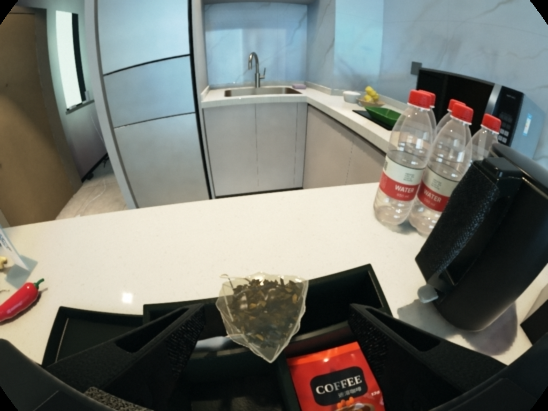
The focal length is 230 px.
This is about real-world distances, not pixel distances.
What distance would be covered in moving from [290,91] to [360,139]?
3.489ft

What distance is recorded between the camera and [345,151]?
0.975 meters

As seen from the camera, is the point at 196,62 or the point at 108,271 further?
the point at 196,62

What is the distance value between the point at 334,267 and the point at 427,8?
147.0 centimetres

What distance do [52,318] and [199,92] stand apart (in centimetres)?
131.6

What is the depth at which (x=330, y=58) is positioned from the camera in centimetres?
127.5

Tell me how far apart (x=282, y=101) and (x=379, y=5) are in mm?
1054

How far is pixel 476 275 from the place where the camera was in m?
0.147

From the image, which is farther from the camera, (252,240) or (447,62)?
(447,62)

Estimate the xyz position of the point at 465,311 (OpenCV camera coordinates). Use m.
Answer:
(0.202, 0.111, 0.159)

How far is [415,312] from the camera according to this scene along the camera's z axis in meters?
0.201

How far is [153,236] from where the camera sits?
303mm

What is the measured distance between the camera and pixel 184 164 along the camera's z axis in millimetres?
1414

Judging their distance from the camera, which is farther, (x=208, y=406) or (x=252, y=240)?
(x=252, y=240)

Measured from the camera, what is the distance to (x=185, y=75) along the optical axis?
1086 mm

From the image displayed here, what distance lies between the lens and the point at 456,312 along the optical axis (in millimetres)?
169

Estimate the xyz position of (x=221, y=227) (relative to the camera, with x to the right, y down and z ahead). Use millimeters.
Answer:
(-77, 32, 323)
